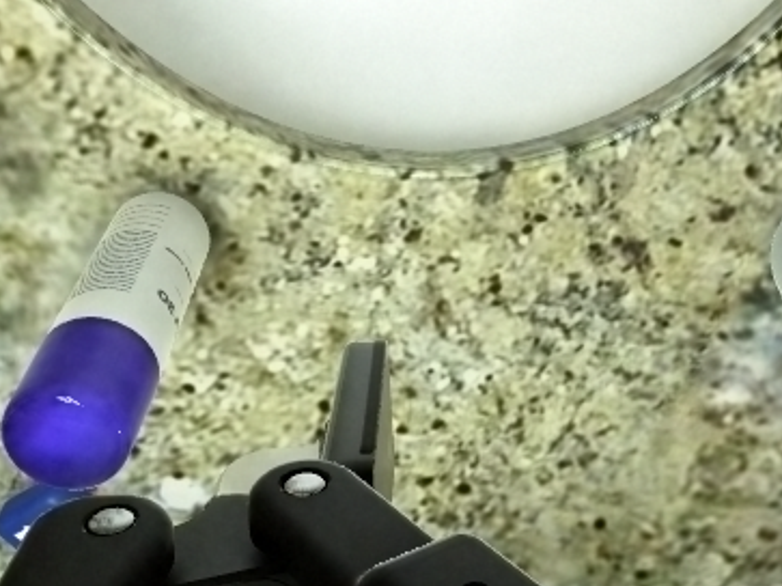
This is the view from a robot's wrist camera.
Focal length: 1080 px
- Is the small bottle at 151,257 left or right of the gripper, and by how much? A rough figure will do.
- left 13 centimeters
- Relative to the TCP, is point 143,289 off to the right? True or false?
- false
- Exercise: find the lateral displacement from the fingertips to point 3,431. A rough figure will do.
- left 15 centimeters
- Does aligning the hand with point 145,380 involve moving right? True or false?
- false
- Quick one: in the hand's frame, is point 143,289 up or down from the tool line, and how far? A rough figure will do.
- down 5 centimeters
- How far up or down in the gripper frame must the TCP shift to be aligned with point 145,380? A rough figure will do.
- down 7 centimeters
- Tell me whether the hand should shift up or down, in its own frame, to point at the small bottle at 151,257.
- down
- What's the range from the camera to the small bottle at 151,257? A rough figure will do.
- 36 centimeters
